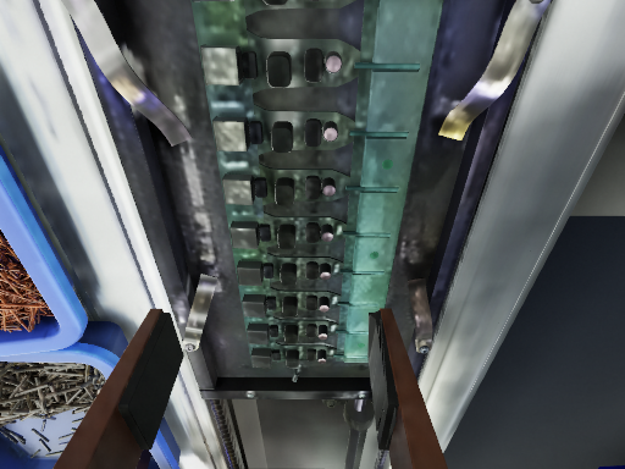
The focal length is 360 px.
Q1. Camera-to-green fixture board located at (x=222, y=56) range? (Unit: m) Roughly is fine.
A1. 0.14

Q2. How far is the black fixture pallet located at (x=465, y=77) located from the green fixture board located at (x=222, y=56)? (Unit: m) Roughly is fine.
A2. 0.10

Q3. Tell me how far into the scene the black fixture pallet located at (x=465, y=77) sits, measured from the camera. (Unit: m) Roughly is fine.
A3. 0.15

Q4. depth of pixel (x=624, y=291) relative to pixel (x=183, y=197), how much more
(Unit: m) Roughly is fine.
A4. 1.16

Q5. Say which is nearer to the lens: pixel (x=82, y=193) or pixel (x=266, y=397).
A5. pixel (x=82, y=193)

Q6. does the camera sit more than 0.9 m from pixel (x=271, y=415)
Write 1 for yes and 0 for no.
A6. 0

